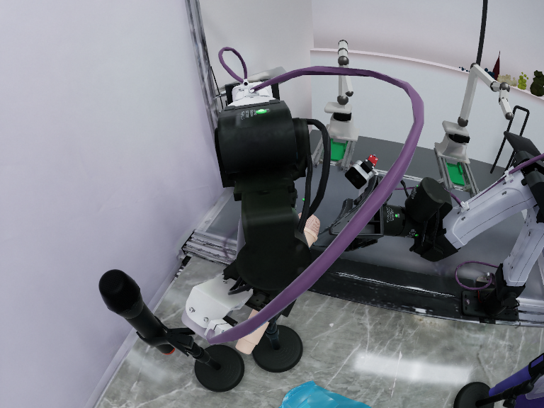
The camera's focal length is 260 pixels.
Seen from the camera, pixel 472,209 lies at a depth of 352 millimetres.
Comparing the black microphone @ 113,294 with the black stand @ 212,360, the nearer to the camera is the black microphone.
From the viewpoint of this photo, pixel 275,195 is 201 millimetres away.
Judging by eye, pixel 79,110 is 377 millimetres from the camera.
Pixel 516,182 is at a depth of 275 millimetres.
